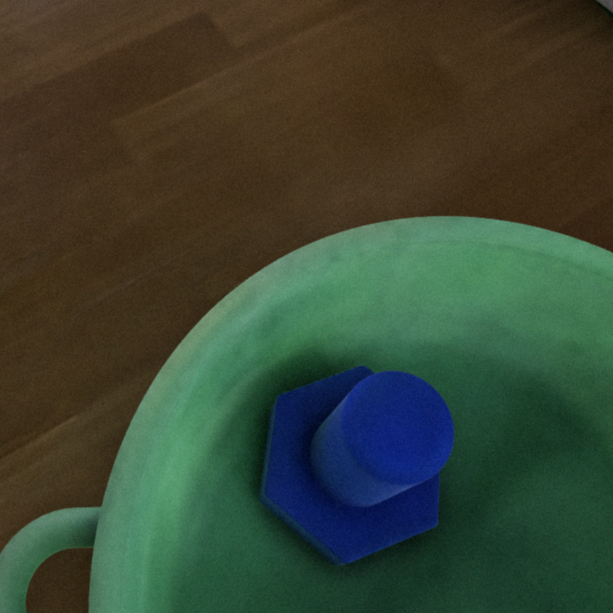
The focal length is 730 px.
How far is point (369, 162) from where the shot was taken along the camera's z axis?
24.1 centimetres

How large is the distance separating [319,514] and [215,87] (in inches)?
5.69

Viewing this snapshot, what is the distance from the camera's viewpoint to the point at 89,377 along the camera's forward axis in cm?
20.2

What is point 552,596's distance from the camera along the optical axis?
197 millimetres

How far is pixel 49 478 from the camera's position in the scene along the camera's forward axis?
0.191 m

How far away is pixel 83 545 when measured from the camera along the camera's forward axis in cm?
14.6

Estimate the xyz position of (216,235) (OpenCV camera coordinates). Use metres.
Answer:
(-0.028, -0.022, 0.224)

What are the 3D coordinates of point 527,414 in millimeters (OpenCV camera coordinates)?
(60, 29, 214)

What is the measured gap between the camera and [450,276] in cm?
19.1

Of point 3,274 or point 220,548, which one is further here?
point 3,274

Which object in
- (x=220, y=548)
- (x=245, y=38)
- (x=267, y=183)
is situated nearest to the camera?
(x=220, y=548)

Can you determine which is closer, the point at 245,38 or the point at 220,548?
the point at 220,548

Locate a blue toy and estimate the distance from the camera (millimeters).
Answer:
[338, 496], 178 millimeters

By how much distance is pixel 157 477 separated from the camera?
0.167 m

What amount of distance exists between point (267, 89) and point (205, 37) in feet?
0.103

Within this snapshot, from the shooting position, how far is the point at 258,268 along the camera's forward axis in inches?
8.74

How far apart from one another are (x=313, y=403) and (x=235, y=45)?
13.6cm

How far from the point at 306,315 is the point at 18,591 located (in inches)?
3.60
